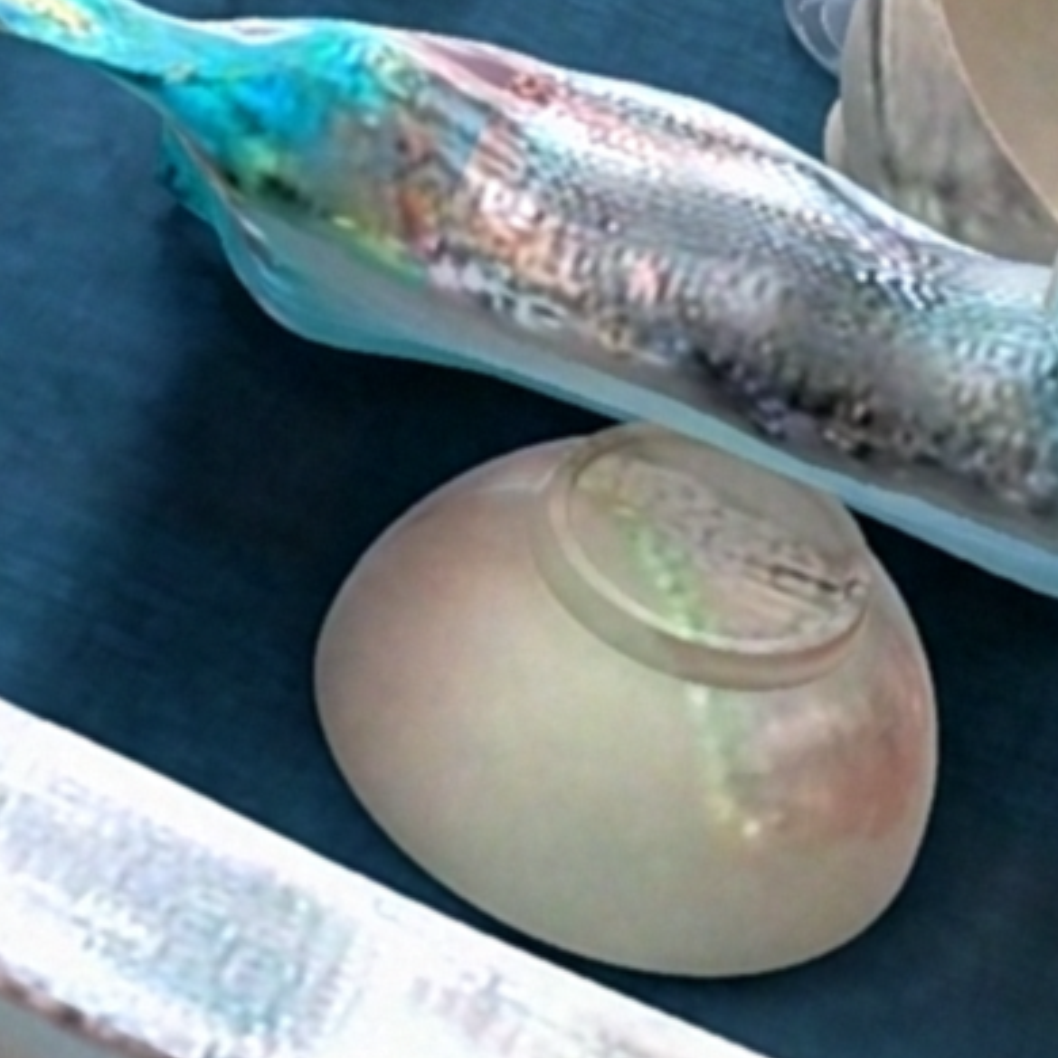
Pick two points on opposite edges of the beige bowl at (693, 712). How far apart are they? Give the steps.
Actual span: about 11.4 cm
Opposite edges: (347, 578), (927, 813)
Apparent span = sqrt((927 - 347)^2 + (813 - 578)^2) = 626 px
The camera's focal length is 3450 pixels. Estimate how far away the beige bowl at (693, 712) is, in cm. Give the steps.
Distance from the camera = focal length * actual span / apparent span = 3450 * 11.4 / 626 = 62.8 cm
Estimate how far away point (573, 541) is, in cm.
60.5
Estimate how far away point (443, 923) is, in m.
0.523
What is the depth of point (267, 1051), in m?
0.502
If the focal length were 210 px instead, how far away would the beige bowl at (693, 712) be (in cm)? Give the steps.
Distance from the camera = focal length * actual span / apparent span = 210 * 11.4 / 626 = 3.8 cm
